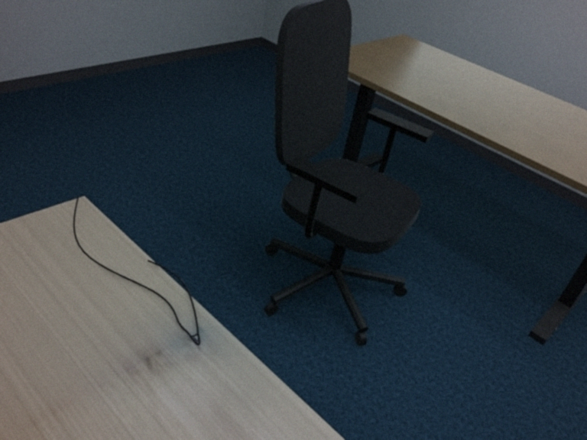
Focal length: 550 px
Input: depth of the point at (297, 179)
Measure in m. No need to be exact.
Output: 2.1 m
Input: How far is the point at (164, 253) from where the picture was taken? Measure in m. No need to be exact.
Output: 2.4 m
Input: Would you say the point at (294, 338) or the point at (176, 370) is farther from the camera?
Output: the point at (294, 338)
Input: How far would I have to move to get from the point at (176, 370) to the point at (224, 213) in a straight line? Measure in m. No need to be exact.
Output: 1.6 m
